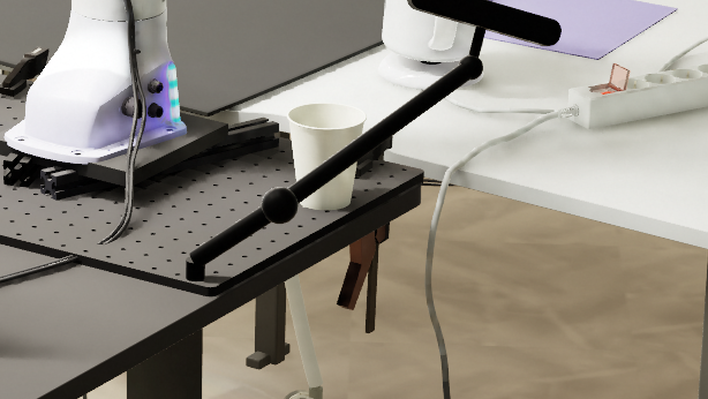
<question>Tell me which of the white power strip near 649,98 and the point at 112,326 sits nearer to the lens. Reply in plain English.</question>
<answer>Between the point at 112,326 and the white power strip near 649,98, the nearer to the camera turns out to be the point at 112,326.</answer>
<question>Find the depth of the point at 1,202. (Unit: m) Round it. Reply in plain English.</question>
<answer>The range from the camera to the point at 1,202 is 3.9 meters.</answer>
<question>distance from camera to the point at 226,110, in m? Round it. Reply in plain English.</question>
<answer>The point at 226,110 is at a depth of 4.4 meters.</answer>
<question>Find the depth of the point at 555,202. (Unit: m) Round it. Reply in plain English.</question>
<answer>The depth of the point at 555,202 is 4.1 meters.</answer>
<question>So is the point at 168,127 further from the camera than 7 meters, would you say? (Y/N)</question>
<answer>N</answer>
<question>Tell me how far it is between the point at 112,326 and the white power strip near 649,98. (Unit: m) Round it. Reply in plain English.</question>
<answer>The straight-line distance between the point at 112,326 and the white power strip near 649,98 is 1.0 meters.</answer>
